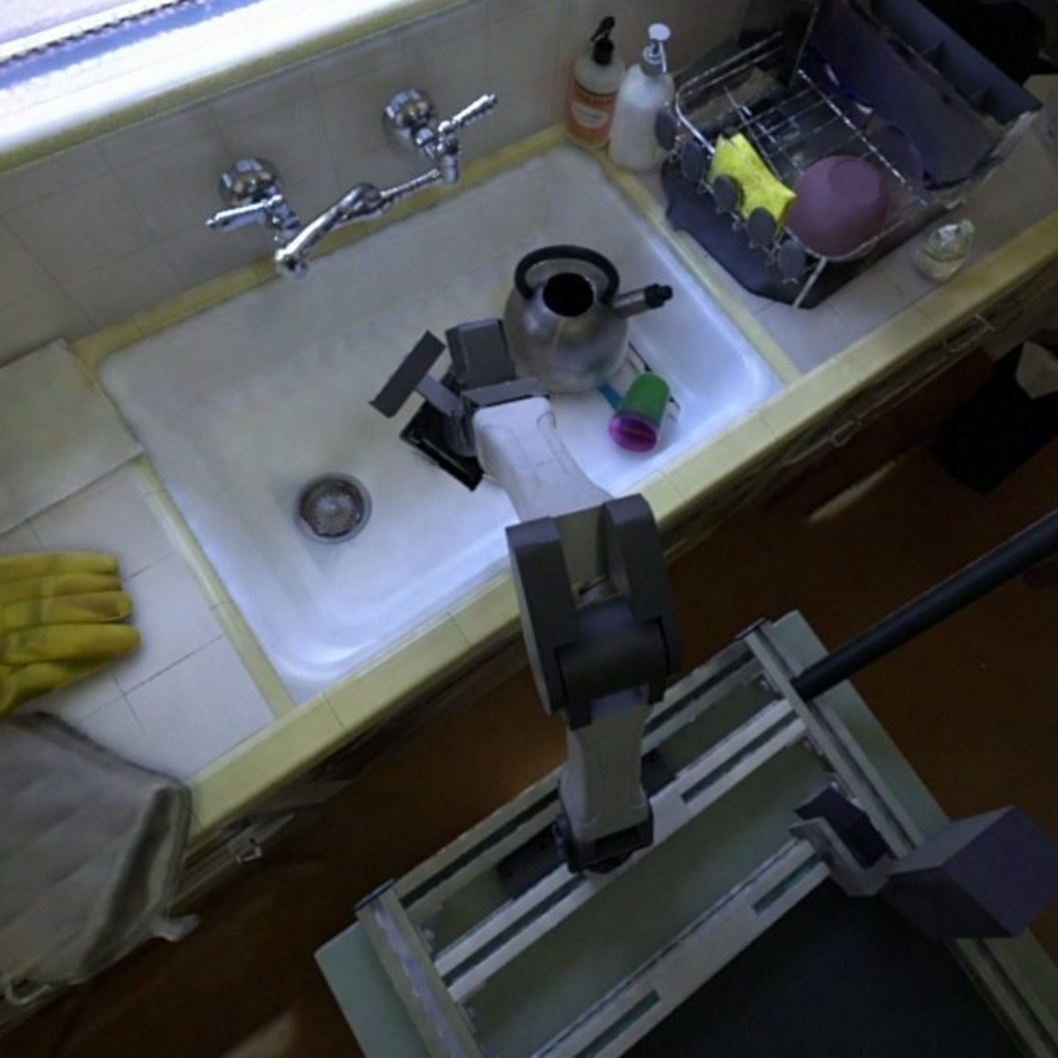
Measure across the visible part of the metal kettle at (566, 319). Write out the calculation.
True size ~ 18.6 cm
Edge pixels: (510, 291), (626, 350)
Apparent size = sqrt((626 - 510)**2 + (350 - 291)**2) = 130 px
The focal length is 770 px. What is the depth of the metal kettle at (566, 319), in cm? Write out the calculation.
Distance = focal length * true size / apparent size = 770 * 18.6 / 130 = 110.2 cm
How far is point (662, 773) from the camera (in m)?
0.807
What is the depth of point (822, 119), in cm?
117.9
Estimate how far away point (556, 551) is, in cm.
46.0
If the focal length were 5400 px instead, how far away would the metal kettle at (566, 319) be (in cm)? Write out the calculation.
Distance = focal length * true size / apparent size = 5400 * 18.6 / 130 = 772.6 cm
